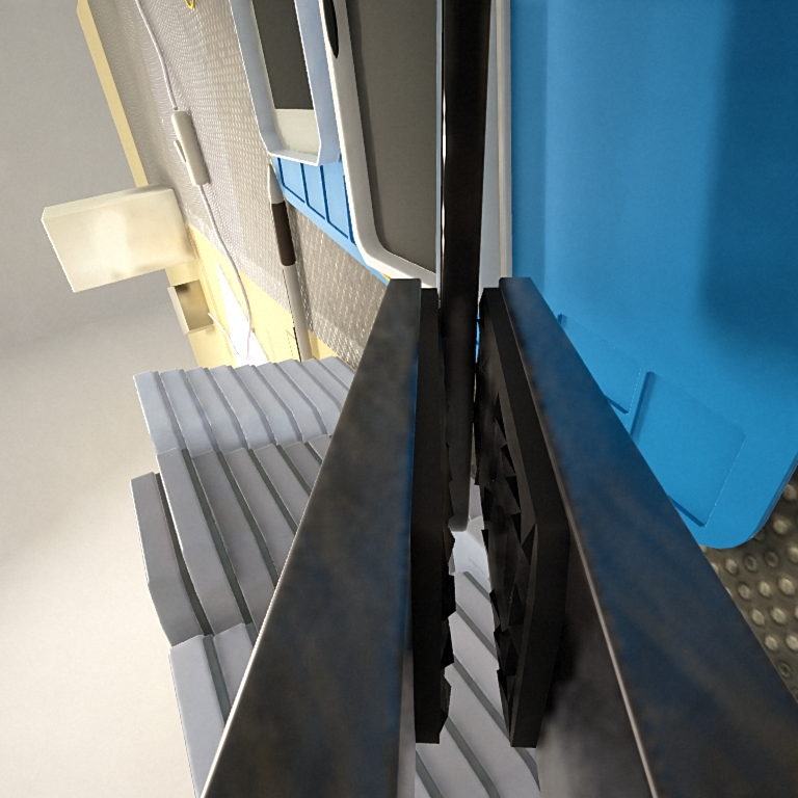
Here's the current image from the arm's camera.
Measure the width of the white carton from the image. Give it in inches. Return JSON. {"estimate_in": 6.6}
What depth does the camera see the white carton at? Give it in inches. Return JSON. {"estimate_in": 30.7}
